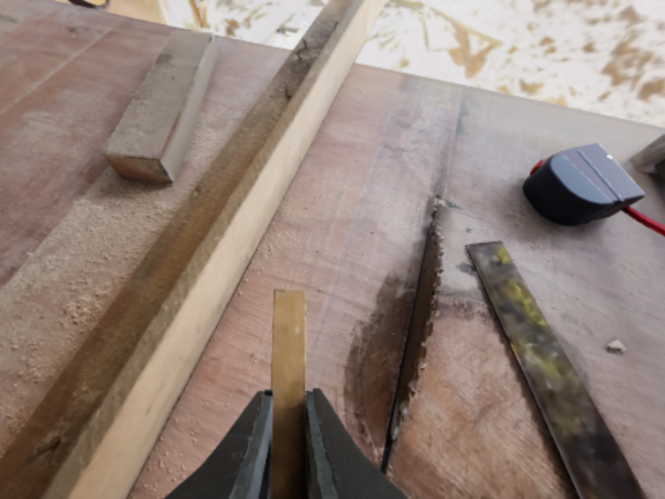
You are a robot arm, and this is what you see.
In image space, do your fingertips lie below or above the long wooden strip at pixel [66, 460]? above
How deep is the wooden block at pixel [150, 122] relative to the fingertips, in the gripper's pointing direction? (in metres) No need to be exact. about 0.24 metres
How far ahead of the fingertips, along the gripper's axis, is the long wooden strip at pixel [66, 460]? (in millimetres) about 16 millimetres
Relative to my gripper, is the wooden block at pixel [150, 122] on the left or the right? left
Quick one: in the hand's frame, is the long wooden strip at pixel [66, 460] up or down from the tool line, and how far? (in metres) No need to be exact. down by 0.05 metres
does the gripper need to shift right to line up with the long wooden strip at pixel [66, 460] no
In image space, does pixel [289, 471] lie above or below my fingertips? below
